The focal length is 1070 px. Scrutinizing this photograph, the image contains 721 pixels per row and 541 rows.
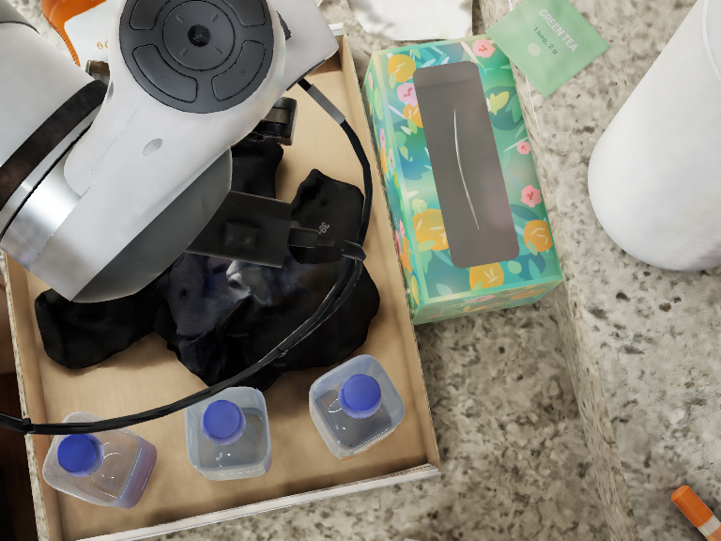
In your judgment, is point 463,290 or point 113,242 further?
point 463,290

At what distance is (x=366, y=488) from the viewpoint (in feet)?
2.89

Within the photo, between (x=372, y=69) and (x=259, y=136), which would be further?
(x=372, y=69)

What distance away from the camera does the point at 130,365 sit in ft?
3.04

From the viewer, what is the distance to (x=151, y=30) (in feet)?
1.53

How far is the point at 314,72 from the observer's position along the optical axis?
1.00 metres

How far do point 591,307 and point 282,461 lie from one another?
293 mm

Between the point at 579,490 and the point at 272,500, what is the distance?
0.27m

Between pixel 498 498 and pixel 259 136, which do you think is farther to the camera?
pixel 498 498

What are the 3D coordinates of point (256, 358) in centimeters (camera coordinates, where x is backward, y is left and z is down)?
(-89.7, 8.7, 7.4)

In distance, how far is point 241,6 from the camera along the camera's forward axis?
1.578 ft

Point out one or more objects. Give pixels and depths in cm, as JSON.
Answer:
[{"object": "green flat packet", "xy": [549, 51], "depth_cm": 88.8}]

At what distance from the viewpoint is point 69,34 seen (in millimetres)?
956

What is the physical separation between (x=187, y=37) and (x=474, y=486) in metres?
0.56

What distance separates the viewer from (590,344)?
0.84m

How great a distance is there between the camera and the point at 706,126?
24.71 inches

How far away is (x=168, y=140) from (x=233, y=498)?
0.49 meters

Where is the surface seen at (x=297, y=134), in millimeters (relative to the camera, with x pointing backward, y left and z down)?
(-983, 58, -125)
